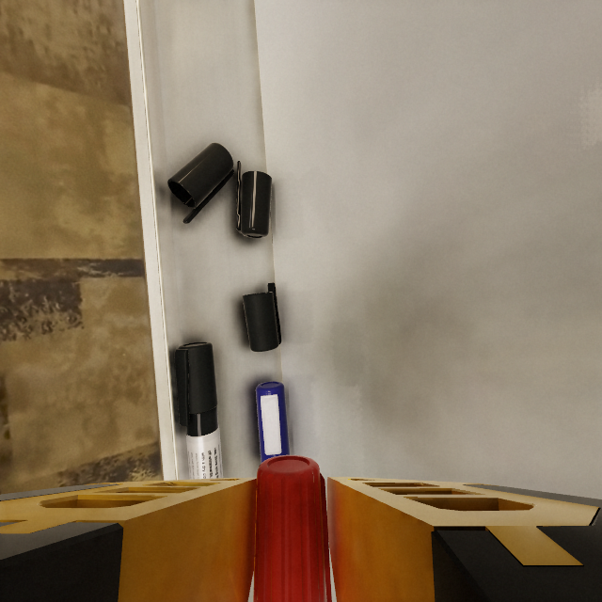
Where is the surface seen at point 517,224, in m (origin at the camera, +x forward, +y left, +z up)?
(0.066, -0.050, 0.018)

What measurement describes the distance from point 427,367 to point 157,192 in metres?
0.128

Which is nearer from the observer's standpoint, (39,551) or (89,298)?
(39,551)

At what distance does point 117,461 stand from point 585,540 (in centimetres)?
105.5

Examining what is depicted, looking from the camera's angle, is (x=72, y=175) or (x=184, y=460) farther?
(x=72, y=175)

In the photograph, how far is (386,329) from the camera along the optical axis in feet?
0.329

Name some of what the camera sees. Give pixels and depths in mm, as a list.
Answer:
- red cap (280, 536): 58 mm
- black cap (200, 380): 130 mm
- whiteboard marker (211, 454): 133 mm

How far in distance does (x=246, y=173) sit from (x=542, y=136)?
12.2 cm

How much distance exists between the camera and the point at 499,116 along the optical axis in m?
0.068

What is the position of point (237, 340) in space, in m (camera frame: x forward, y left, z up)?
(0.156, 0.035, -0.022)

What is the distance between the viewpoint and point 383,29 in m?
0.092

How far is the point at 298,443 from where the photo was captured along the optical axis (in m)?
0.156

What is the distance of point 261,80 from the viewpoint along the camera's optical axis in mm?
162

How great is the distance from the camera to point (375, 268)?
102 mm

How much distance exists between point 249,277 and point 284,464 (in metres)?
0.108

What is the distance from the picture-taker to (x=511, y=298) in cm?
6.8

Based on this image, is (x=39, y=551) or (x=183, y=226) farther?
(x=183, y=226)

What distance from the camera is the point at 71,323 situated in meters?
0.761
